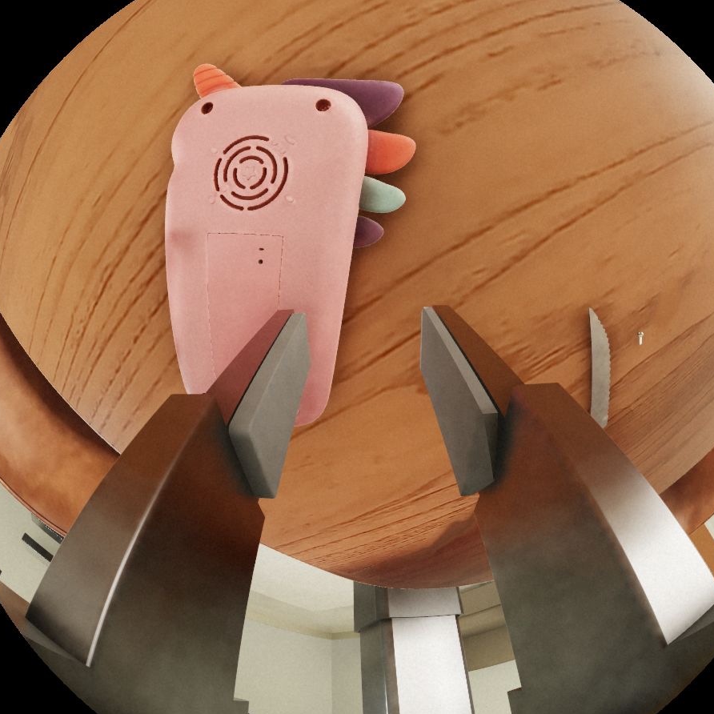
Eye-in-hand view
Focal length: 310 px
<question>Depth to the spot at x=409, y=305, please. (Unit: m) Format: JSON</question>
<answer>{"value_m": 0.121}</answer>
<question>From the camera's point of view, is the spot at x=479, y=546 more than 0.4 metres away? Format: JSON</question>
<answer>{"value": false}</answer>
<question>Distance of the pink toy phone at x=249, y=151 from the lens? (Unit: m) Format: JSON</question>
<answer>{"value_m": 0.072}</answer>
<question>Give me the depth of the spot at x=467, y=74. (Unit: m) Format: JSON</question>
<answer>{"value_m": 0.074}</answer>
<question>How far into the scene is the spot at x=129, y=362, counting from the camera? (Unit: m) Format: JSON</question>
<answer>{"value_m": 0.134}</answer>
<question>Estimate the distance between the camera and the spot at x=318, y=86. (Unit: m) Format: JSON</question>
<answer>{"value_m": 0.068}</answer>
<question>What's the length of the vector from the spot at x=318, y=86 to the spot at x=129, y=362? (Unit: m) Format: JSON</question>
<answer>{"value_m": 0.154}</answer>
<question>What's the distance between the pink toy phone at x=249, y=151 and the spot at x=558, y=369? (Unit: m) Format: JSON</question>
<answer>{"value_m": 0.165}</answer>
